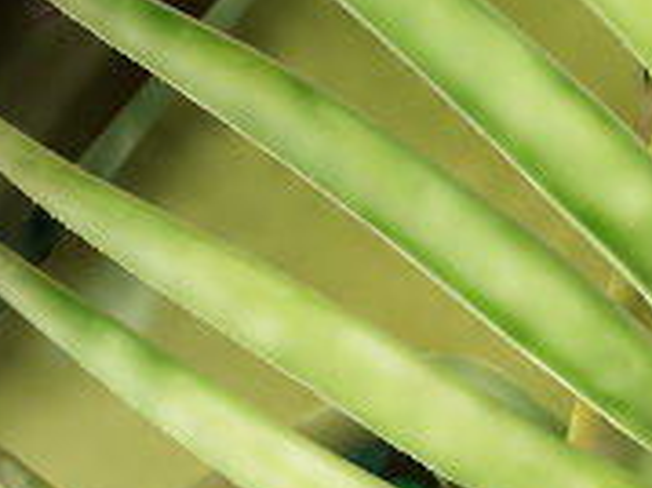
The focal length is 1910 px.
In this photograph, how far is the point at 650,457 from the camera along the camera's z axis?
135mm

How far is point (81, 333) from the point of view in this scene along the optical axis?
0.119 metres

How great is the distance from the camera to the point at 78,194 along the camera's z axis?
117 millimetres

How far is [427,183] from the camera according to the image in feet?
0.382

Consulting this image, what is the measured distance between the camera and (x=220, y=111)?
0.382 ft

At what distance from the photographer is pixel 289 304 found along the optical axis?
11.4cm

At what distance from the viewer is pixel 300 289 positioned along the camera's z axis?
4.54 inches

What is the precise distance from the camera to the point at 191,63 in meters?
0.116

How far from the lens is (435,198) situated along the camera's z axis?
11.6cm
